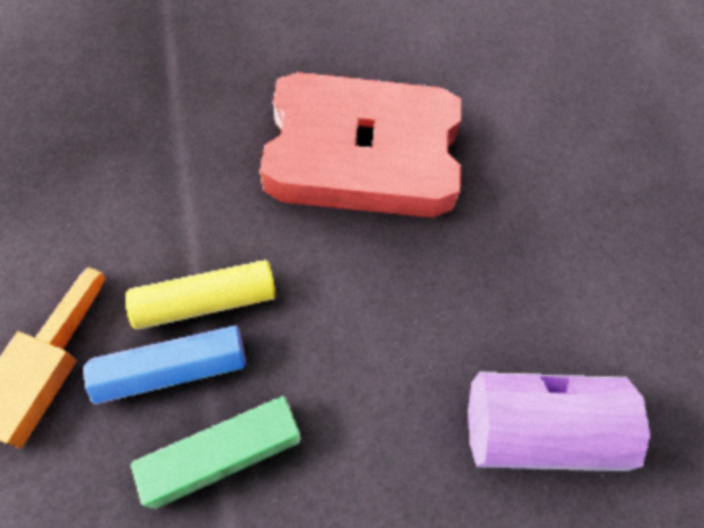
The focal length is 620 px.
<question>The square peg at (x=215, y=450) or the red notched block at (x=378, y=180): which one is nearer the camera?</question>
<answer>The square peg</answer>
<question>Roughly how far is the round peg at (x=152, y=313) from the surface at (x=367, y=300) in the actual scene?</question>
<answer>0.083 m</answer>
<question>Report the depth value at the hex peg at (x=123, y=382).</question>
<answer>0.223 m</answer>
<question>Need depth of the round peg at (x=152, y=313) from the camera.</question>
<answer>0.234 m</answer>
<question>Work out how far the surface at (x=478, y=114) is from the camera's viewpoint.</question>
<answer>0.297 m</answer>
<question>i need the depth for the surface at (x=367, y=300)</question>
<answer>0.254 m</answer>
